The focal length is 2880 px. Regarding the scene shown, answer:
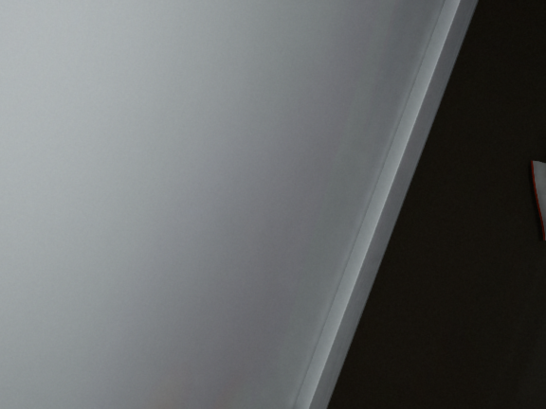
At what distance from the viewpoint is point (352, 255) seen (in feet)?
5.601

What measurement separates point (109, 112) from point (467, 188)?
1.074 metres

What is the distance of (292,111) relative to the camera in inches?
56.56

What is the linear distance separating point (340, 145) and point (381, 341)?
646 millimetres

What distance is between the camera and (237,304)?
1473 millimetres

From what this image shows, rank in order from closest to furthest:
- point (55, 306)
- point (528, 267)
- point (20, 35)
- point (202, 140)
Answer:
1. point (20, 35)
2. point (55, 306)
3. point (202, 140)
4. point (528, 267)

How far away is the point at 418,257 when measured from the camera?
2.200m

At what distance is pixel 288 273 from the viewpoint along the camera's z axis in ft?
5.125

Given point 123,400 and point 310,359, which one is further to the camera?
point 310,359

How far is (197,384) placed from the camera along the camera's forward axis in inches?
57.18

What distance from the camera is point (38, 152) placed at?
107.5 cm

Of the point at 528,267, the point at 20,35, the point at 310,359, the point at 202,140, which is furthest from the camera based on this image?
the point at 528,267

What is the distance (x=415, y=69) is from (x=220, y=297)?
0.311 metres

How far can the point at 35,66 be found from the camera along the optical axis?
40.79 inches

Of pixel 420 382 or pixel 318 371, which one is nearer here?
pixel 318 371

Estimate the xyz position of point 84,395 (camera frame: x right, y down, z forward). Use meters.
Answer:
(-0.082, 0.083, 1.257)

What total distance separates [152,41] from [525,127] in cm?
105.3

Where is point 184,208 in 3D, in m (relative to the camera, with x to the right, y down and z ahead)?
(-0.040, 0.002, 1.305)

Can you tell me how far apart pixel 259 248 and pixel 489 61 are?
2.474 feet

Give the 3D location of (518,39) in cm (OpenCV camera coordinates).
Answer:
(18.7, -12.6, 219.3)

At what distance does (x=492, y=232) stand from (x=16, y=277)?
1.117m

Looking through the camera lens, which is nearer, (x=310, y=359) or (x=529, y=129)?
(x=310, y=359)

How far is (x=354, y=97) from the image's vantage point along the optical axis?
61.48 inches
